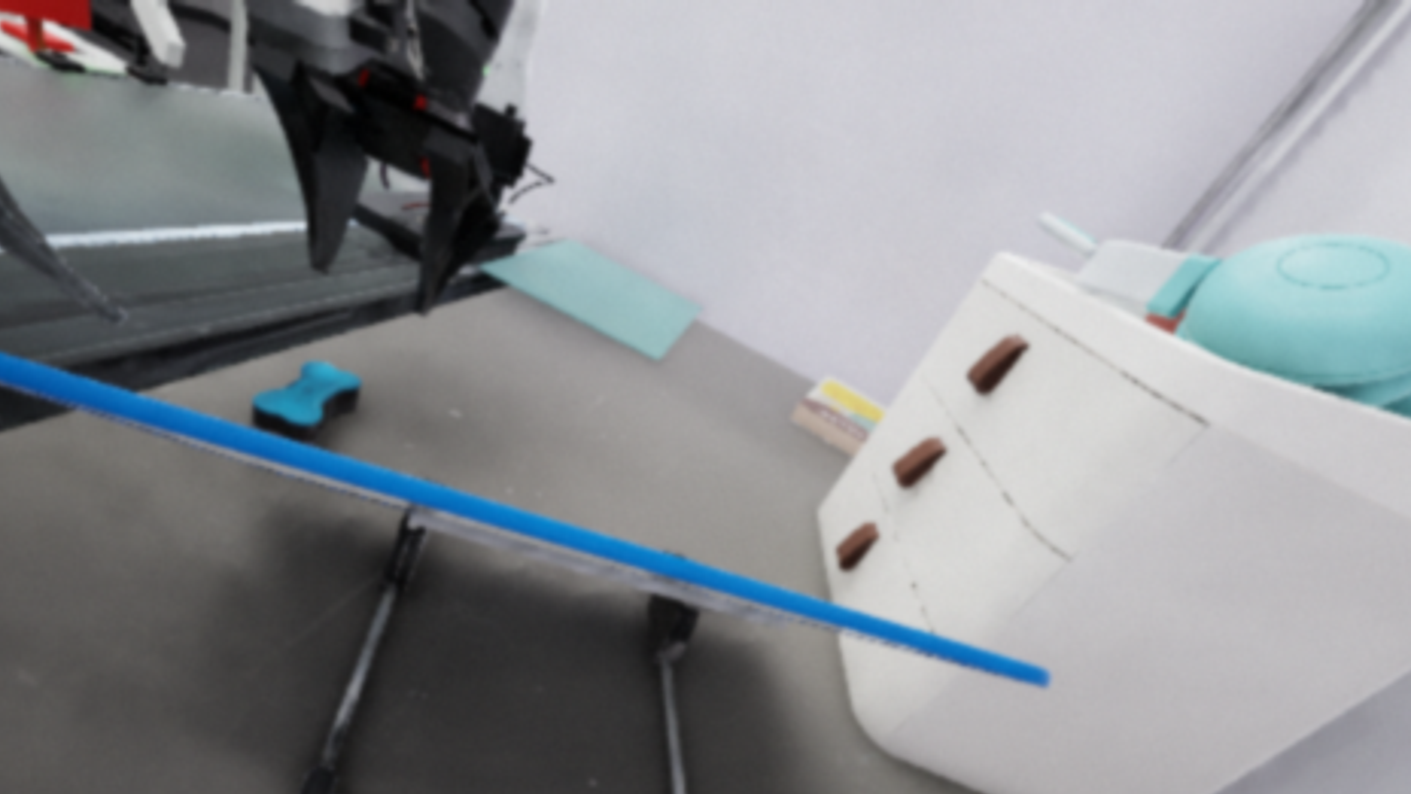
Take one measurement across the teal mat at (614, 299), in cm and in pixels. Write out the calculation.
Actual size ~ 24.1 cm
Endpoints: (522, 252), (680, 334)
Apparent size = sqrt((680 - 522)**2 + (334 - 252)**2) = 178 px
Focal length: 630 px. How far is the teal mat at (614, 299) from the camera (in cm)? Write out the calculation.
Depth = focal length * actual size / apparent size = 630 * 24.1 / 178 = 85.3 cm
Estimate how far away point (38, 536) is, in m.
0.27
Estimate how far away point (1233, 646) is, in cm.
29.8
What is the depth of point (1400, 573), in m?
0.27
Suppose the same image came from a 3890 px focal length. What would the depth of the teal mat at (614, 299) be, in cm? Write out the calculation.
Depth = focal length * actual size / apparent size = 3890 * 24.1 / 178 = 526.7 cm
